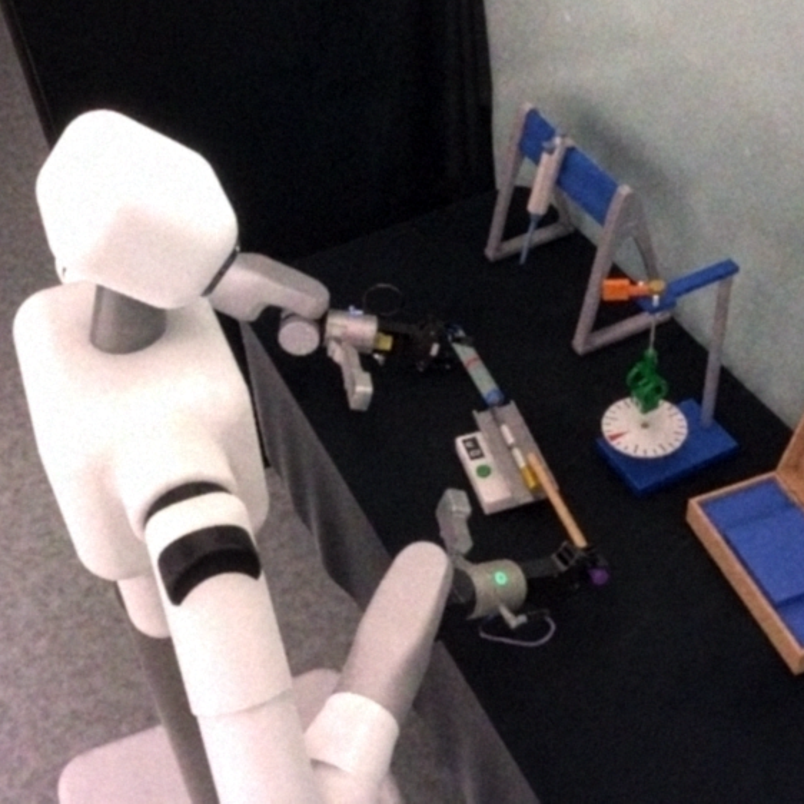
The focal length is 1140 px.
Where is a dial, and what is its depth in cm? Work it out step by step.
Position in the image: (615, 428)
Endpoints: (602, 425), (686, 432)
Span in pixels = sqrt((686 - 602)^2 + (432 - 425)^2) = 84 px
Actual span ≈ 11.2 cm
Depth = focal length * actual span / span in pixels = 1140 * 11.2 / 84 = 152.0 cm
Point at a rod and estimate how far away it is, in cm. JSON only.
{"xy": [580, 542], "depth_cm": 141.4}
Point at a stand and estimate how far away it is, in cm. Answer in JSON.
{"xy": [707, 434], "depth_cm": 160.7}
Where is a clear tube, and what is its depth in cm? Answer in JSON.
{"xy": [481, 379], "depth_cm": 167.7}
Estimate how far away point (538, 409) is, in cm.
170.3
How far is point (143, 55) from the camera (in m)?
1.945
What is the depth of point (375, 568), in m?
1.661
